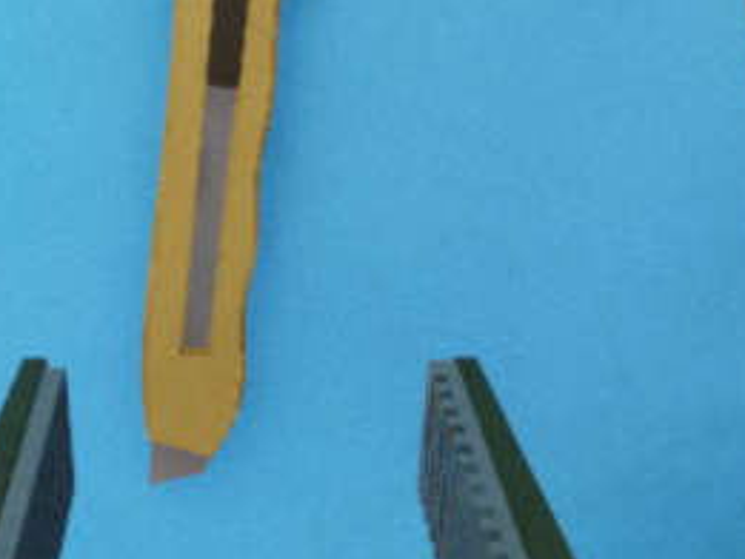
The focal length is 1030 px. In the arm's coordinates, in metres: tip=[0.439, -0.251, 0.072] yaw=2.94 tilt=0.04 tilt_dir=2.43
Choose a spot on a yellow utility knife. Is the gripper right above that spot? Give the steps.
Yellow utility knife: pixel (212, 112)
Going straight down, the gripper lands at: (237, 276)
Gap right in the picture ≈ -0.004 m
Gap up in the picture ≈ 0.034 m
Picture right, in the arm's axes = (cos(yaw), sin(yaw)) = (cos(2.94), sin(2.94)) = (-0.980, 0.200)
Picture up, in the arm's axes = (-sin(yaw), cos(yaw)) = (-0.200, -0.980)
Move = gap right · picture right + gap up · picture up = -0.004 · (-0.980, 0.200) + 0.034 · (-0.200, -0.980) = (-0.003, -0.034) m
New position = tip + move = (0.439, -0.251) + (-0.003, -0.034) = (0.436, -0.285) m
Distance to move = √((-0.003)² + (-0.034)²) = 0.034 m
Lined up (within 0.02 m)? 0.034 ≥ 0.02, so no
